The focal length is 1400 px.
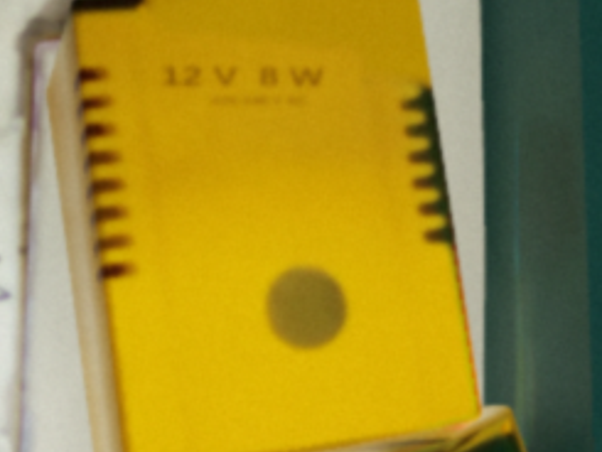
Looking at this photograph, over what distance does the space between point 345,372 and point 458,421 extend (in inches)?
0.80

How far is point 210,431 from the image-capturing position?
0.700ft

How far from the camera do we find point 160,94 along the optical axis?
0.720ft

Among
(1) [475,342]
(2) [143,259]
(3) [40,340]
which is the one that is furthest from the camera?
(1) [475,342]

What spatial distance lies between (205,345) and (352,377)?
2.4 cm

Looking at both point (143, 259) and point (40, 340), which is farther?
point (40, 340)

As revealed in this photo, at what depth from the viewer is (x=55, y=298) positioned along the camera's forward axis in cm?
25.7

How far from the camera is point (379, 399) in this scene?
22.1 centimetres

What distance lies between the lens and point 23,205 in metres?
0.258

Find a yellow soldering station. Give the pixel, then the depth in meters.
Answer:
(187, 138), 0.219 meters

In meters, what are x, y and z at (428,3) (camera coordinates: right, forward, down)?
(0.026, 0.287, -0.046)

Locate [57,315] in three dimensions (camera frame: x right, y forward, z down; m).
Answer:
(-0.045, 0.257, 0.017)

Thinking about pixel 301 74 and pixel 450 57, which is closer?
pixel 301 74

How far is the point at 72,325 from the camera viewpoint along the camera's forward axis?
10.12 inches

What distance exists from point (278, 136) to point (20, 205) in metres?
0.060

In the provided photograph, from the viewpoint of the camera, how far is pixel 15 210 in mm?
257

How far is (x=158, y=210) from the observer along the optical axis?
0.216 m

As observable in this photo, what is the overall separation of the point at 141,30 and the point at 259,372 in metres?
0.057
